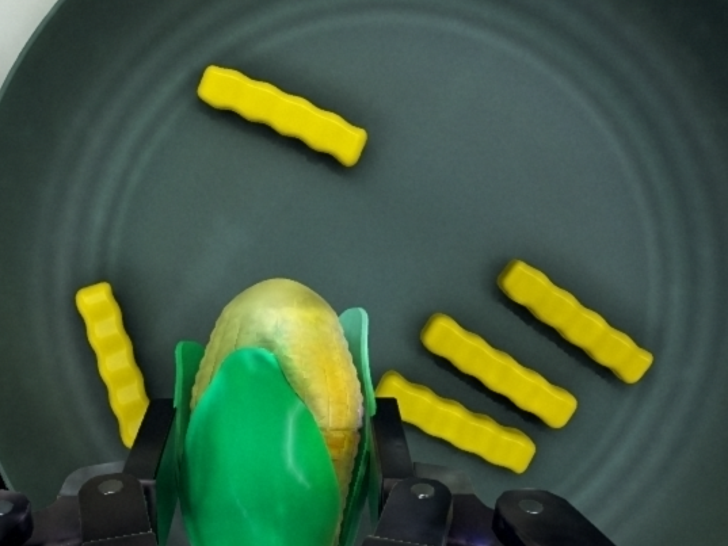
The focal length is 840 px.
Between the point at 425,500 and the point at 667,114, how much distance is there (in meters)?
0.162

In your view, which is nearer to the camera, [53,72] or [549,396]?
[53,72]

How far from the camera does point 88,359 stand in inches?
10.41

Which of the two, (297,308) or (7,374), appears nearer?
(297,308)

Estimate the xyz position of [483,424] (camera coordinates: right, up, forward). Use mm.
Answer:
(37, -47, 261)

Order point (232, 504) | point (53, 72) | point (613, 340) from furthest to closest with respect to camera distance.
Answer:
point (613, 340) → point (53, 72) → point (232, 504)

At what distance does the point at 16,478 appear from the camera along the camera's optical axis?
0.793 ft

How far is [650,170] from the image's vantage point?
266 millimetres

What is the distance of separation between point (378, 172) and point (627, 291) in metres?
0.087

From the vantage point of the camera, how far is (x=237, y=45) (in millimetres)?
258

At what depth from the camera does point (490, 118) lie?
0.263m

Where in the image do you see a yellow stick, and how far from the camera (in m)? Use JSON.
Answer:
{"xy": [342, 148], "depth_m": 0.251}

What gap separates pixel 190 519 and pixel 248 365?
3.9 centimetres

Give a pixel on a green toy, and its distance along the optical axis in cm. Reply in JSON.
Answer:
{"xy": [241, 458], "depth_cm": 16.9}

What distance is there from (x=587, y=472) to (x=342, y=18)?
0.539ft

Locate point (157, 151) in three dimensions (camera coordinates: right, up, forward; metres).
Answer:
(-0.065, 0.038, 0.260)

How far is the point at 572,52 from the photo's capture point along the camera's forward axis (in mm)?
261

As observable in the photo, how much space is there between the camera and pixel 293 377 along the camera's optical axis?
6.94 inches

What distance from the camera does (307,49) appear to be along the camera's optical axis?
0.850 ft
